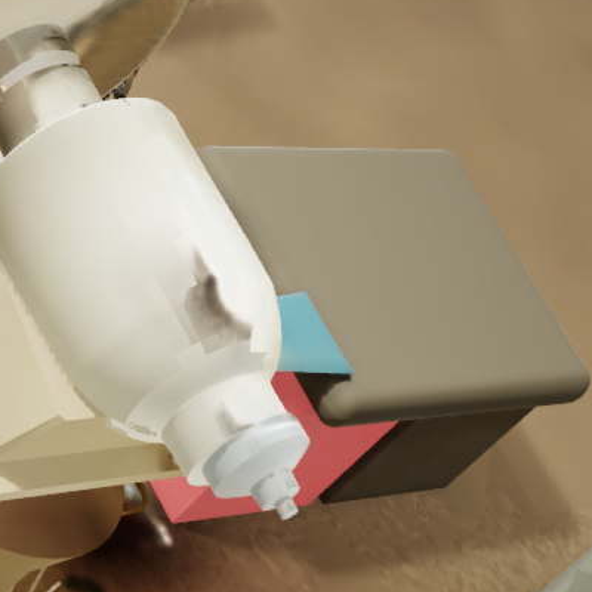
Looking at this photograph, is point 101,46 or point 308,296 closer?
point 101,46

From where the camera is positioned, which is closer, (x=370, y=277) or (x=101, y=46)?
(x=101, y=46)

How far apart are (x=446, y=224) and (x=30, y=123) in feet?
2.840

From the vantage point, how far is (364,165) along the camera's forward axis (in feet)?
8.594

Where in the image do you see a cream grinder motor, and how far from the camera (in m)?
(172, 330), 1.752 m

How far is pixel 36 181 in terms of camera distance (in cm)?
179.1

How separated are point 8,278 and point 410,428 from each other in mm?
792

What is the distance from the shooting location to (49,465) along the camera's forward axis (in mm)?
1833

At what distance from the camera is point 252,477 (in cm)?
176.8

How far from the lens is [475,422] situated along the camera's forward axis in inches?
103.18

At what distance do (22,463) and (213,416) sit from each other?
14.2 centimetres

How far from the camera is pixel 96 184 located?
178.0cm

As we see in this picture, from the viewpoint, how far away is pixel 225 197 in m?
2.453

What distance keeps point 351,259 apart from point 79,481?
2.320ft

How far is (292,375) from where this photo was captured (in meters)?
2.414

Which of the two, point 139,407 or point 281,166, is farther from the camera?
point 281,166

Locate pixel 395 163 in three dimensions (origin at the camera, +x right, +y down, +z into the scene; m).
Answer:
(0.096, -0.128, 2.657)

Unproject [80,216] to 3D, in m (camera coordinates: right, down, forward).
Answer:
(-0.138, -0.051, 1.775)
